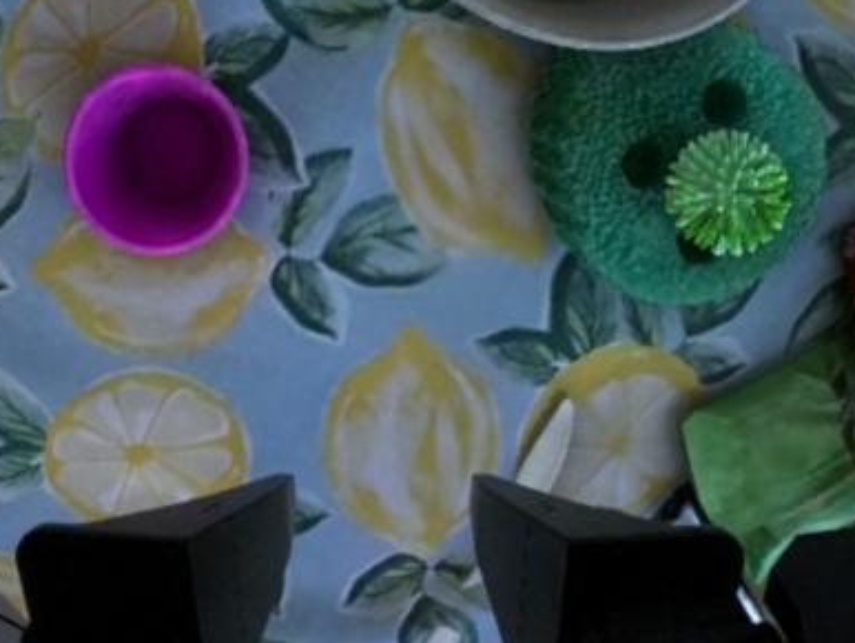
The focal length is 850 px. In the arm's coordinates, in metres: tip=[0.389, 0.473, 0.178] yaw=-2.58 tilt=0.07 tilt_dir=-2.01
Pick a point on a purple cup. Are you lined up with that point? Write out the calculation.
Purple cup: at (120, 140)
Spot straight below the gripper: (367, 343)
Error right in the picture ≈ -0.084 m
Error up in the picture ≈ 0.073 m
Picture right, in the arm's axes = (cos(yaw), sin(yaw)) = (cos(-2.58), sin(-2.58)) = (-0.846, -0.533)
Picture up, in the arm's axes = (-sin(yaw), cos(yaw)) = (0.533, -0.846)
Move = error right × picture right + error up × picture up = -0.084 × (-0.846, -0.533) + 0.073 × (0.533, -0.846) = (0.110, -0.017) m
New position = tip + move = (0.389, 0.473) + (0.110, -0.017) = (0.499, 0.456) m
Length of the move = √(0.110² + (-0.017)²) = 0.111 m
Lined up (within 0.02 m)? 0.111 ≥ 0.02, so no
